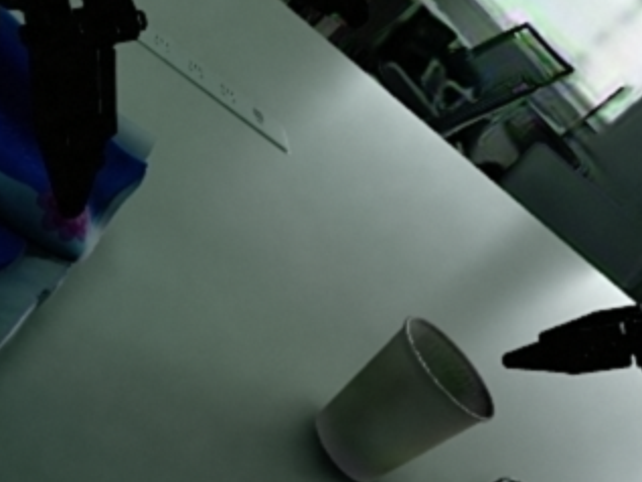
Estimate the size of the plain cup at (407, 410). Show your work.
Real span ≈ 10.5 cm
Edge pixels: (345, 473), (464, 354)
Span in pixels = √((464 − 345)² + (473 − 354)²) = 168 px
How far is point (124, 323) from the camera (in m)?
0.44
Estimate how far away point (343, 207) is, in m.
0.84
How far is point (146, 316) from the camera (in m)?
0.46
